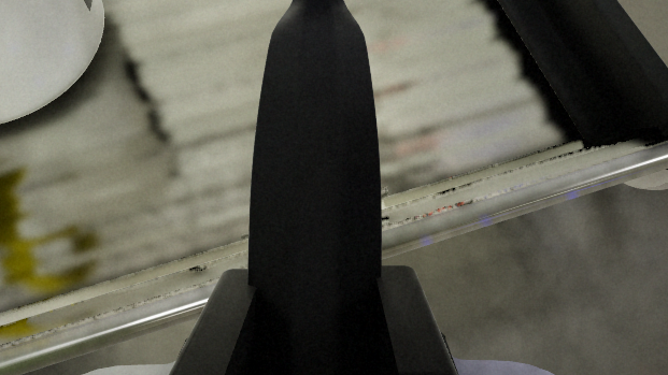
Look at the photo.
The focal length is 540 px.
Q1. Calculate the distance from pixel column 3, row 171 to pixel column 540, row 15. Report lengths in cm. Format: JSON
A1. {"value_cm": 19.9}

Q2. Can you tell how far pixel column 613, row 307 is from the camera, in cm? Format: JSON
A2. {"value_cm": 20.7}

Q3. In this image, which is closer: pixel column 325, row 82 or pixel column 3, row 171? Format: JSON
A3. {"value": "pixel column 325, row 82"}

Q4. Which is nearer to us in this shot, pixel column 550, row 192 or pixel column 506, row 221? Format: JSON
A4. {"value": "pixel column 550, row 192"}

Q5. Distance of pixel column 505, row 117 from the lens, in cm? Format: JSON
A5. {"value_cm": 18.9}

Q6. What's the range from the camera to pixel column 540, row 15, in cm? Format: JSON
A6. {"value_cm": 20.4}

Q7. Distance between pixel column 506, row 221 and pixel column 505, row 117 please
Report lengths in cm. Format: JSON
A7. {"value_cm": 5.2}

